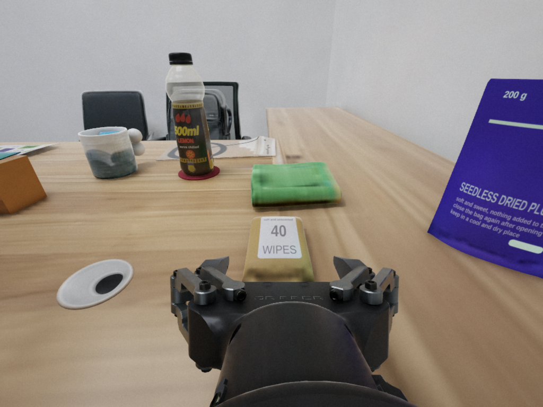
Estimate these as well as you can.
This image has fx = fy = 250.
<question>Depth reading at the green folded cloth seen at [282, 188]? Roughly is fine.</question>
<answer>16 in</answer>
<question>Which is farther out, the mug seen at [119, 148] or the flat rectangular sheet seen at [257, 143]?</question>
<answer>The flat rectangular sheet</answer>
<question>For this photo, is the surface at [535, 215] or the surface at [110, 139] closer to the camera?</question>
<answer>The surface at [535, 215]</answer>
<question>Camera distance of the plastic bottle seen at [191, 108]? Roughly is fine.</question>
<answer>18 in</answer>
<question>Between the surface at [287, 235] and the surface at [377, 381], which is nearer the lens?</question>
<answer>The surface at [377, 381]</answer>
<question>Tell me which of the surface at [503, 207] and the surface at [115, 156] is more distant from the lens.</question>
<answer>The surface at [115, 156]</answer>
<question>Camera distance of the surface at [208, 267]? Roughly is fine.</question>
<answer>6 in</answer>
